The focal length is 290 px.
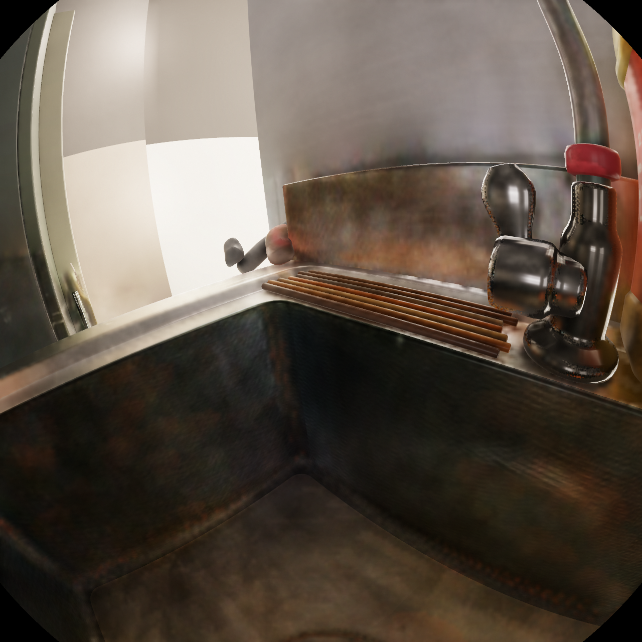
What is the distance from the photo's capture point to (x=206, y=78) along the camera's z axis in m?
1.009

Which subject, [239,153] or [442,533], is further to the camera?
[239,153]

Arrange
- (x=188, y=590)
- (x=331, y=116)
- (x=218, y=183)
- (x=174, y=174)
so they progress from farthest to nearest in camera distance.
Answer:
(x=218, y=183) > (x=174, y=174) > (x=331, y=116) > (x=188, y=590)

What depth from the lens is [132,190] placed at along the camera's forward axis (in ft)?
3.040

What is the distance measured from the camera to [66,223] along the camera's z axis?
626 millimetres

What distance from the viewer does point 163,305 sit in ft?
0.703

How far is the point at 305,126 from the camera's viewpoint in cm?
29.9

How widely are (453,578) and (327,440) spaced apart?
16.8 cm

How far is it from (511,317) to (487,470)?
0.088 m

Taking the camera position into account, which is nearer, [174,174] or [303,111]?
[303,111]

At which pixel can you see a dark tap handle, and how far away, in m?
(551, 284), 0.089 m

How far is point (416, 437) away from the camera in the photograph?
6.29 inches

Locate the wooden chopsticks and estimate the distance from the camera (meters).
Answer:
(440, 335), 0.132 meters

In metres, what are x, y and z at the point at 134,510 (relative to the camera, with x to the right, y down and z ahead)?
(-0.153, 0.155, 0.162)

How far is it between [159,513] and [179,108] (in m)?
1.541

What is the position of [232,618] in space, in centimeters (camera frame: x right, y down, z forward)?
(-6.8, 22.8, 12.6)

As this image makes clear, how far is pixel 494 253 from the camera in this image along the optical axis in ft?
0.348

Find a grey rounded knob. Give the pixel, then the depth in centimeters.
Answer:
(234,246), 30.8 centimeters

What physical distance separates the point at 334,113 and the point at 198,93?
1.340 meters

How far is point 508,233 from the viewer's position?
107mm
